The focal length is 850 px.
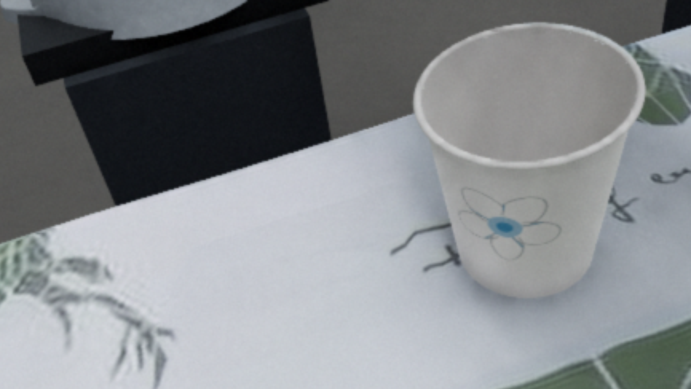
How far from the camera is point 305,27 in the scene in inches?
19.03

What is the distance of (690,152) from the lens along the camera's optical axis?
0.359m

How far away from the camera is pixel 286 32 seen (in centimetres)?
48.1

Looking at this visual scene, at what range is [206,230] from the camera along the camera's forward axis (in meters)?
0.362

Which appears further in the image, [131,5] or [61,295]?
[131,5]

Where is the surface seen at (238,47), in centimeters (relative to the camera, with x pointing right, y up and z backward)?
(-6.0, 8.3, -47.7)

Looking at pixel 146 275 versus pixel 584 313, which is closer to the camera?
pixel 584 313

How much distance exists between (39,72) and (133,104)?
0.172 feet

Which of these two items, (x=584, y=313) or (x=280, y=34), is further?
(x=280, y=34)

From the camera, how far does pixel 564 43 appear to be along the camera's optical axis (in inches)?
11.90

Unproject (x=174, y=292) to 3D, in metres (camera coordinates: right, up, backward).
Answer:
(-0.068, -0.039, -0.339)

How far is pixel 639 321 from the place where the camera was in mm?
303

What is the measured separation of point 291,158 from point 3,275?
13.2cm

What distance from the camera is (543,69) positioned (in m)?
0.312

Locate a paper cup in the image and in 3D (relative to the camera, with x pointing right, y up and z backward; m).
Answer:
[565,128], at (0.084, 0.025, -0.323)

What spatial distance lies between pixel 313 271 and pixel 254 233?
1.38 inches

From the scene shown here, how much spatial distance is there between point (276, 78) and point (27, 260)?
0.192 m

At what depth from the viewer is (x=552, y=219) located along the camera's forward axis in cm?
27.7
